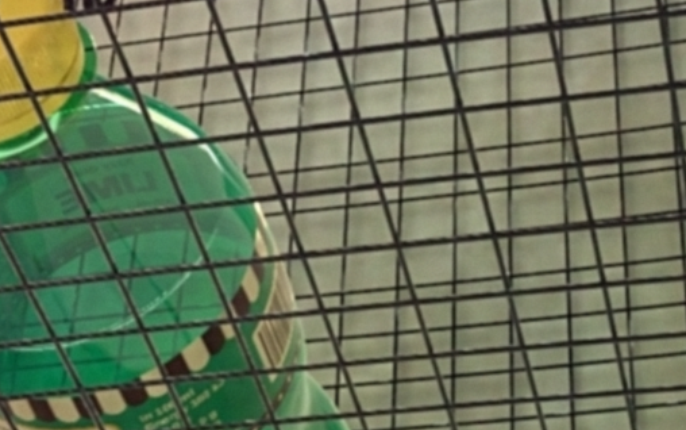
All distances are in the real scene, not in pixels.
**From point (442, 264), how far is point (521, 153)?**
35 millimeters

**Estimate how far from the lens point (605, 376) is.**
482 millimeters

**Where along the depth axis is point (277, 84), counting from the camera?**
559 millimeters

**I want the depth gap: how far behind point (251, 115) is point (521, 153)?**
243 millimeters

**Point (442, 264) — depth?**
511 millimeters

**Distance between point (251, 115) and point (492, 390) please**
212 millimeters

